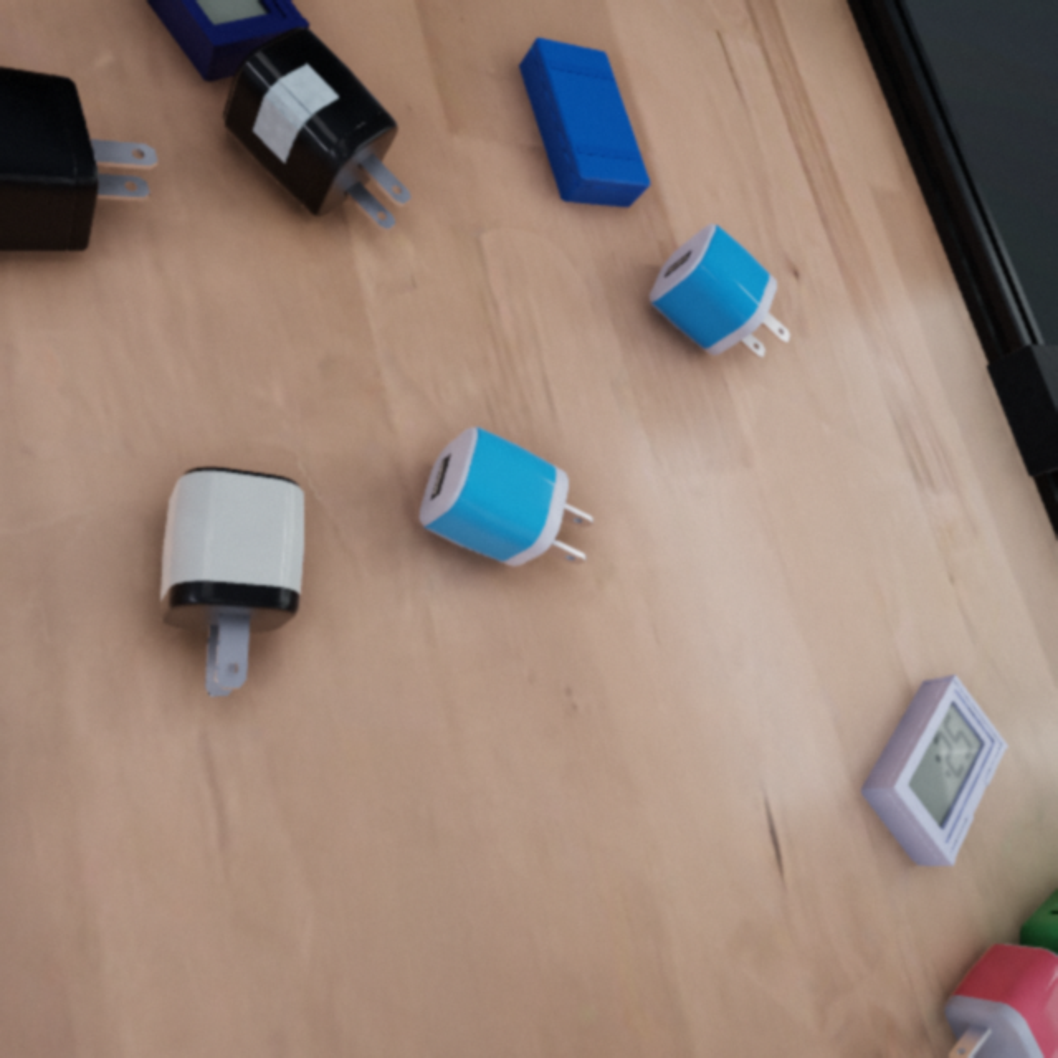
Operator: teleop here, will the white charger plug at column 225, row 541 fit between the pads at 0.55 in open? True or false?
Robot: false
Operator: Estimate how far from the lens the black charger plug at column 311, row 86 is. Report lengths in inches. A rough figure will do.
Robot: 9 in
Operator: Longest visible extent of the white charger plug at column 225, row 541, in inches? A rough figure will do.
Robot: 2 in
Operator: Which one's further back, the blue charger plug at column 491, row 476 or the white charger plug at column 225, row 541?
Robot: the blue charger plug
